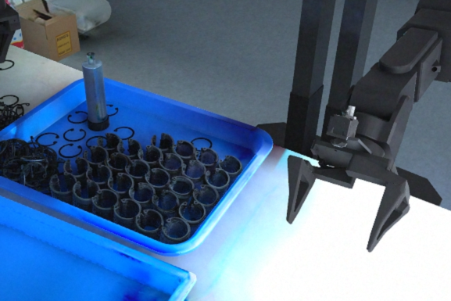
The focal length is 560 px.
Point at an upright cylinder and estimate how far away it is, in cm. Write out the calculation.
Pixel: (96, 94)
Edges: (84, 88), (104, 86)
Size in pixels = sqrt((104 - 84)**2 + (88 - 86)**2) = 20 px
Real size ~ 3.2 cm
Distance = focal length * real size / size in pixels = 560 * 3.2 / 20 = 89.6 cm
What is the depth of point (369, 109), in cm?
70.0
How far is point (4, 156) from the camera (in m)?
0.846
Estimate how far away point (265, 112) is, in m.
2.333
